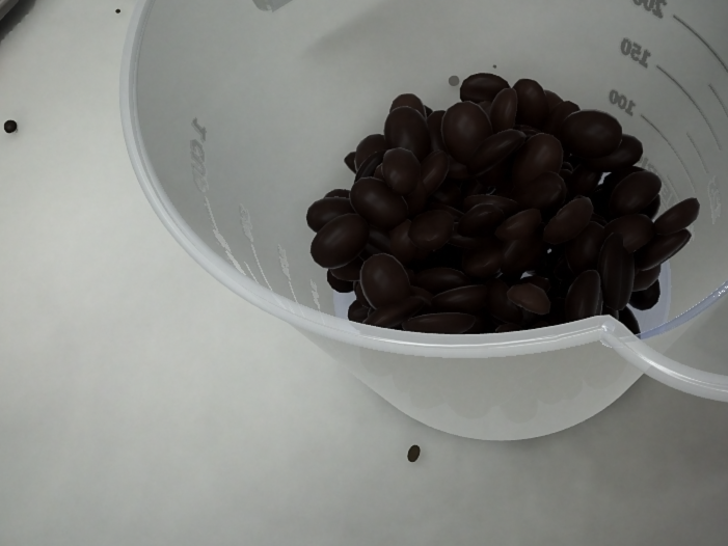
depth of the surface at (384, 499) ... 14.4 centimetres
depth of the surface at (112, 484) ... 15.6 centimetres
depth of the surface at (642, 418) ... 14.0 centimetres
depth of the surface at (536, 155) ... 12.7 centimetres
